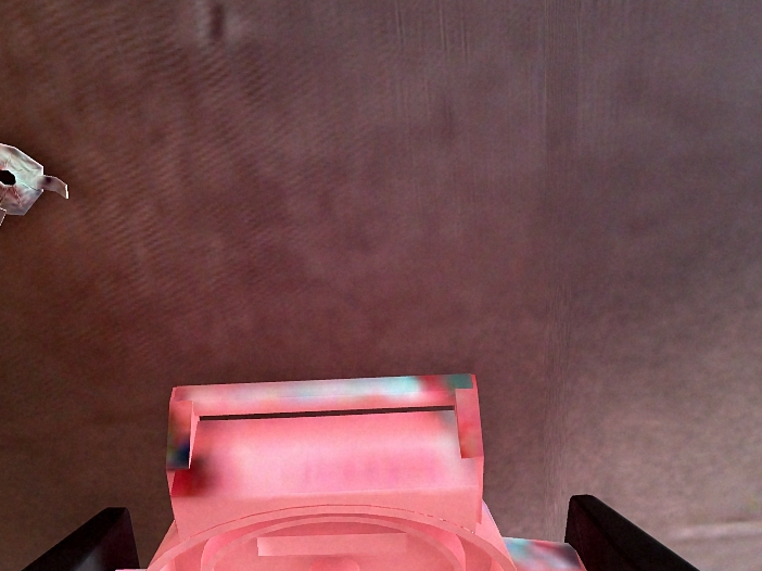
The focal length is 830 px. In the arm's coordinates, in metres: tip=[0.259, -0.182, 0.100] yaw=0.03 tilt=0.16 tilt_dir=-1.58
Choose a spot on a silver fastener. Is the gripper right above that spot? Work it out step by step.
Silver fastener: pixel (16, 165)
Where the gripper would land: (350, 412)
Gap right in the picture: about -0.040 m
Gap up in the picture: about 0.044 m
Picture right, in the arm's axes = (cos(yaw), sin(yaw)) = (cos(0.03), sin(0.03)) = (1.000, 0.030)
Picture up, in the arm's axes = (-sin(yaw), cos(yaw)) = (-0.030, 1.000)
Move = gap right * picture right + gap up * picture up = -0.040 * (1.000, 0.030) + 0.044 * (-0.030, 1.000) = (-0.041, 0.043) m
Goal = tip + move = (0.259, -0.182) + (-0.041, 0.043) = (0.218, -0.139) m
Distance to move = sqrt((-0.041)^2 + 0.043^2) = 0.059 m
Lined up (within 0.02 m)? 0.059 >= 0.02, so no
